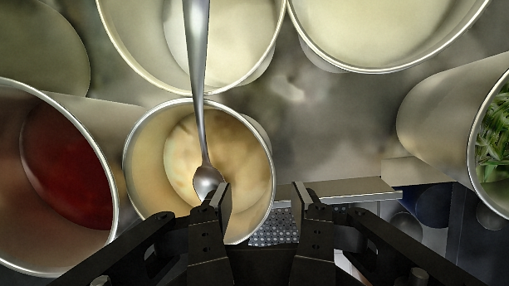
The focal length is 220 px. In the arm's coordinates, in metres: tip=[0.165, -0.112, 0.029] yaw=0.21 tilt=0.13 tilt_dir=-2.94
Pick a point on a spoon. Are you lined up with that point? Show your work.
Spoon: pixel (198, 40)
Where the gripper would land: (269, 170)
Error right in the image ≈ -0.036 m
Error up in the image ≈ 0.099 m
Image right, in the arm's axes = (cos(yaw), sin(yaw)) = (cos(0.21), sin(0.21)) = (0.978, 0.208)
Image up, in the arm's axes = (-sin(yaw), cos(yaw)) = (-0.208, 0.978)
Move = error right · image right + error up · image up = -0.036 · (0.978, 0.208) + 0.099 · (-0.208, 0.978) = (-0.056, 0.089) m
Target = tip + move = (0.165, -0.112) + (-0.056, 0.089) = (0.109, -0.023) m
Length of the move = √((-0.056)² + 0.089²) = 0.105 m
Lined up (within 0.02 m)? 0.105 ≥ 0.02, so no
